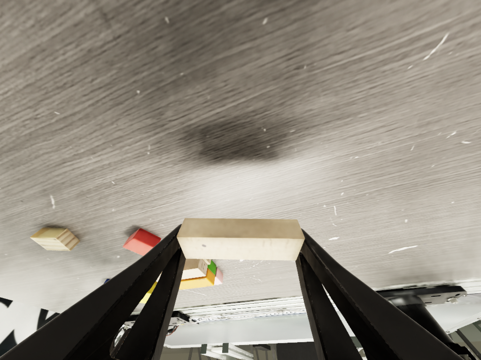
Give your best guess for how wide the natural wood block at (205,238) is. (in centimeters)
Roughly 2.8 cm
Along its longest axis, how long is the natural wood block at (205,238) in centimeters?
Roughly 7.4 cm
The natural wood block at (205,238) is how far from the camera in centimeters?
Roughly 8.3 cm
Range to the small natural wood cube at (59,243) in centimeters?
Roughly 17.5 cm
